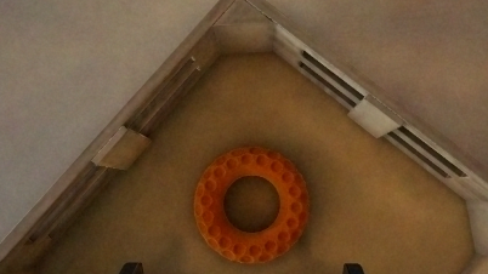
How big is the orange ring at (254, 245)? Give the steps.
Physical size ≈ 8.8 cm
Edges: (251, 146), (251, 264)
Size in pixels = 264 - 146 = 118 px
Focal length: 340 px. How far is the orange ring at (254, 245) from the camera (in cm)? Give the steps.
Distance from the camera = focal length × physical size / size in pixels = 340 × 8.8 / 118 = 25.4 cm
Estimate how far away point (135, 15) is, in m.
0.299
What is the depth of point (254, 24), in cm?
24.3
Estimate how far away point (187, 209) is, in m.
0.271
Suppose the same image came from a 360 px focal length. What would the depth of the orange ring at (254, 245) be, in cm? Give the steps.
Distance from the camera = focal length × physical size / size in pixels = 360 × 8.8 / 118 = 26.8 cm
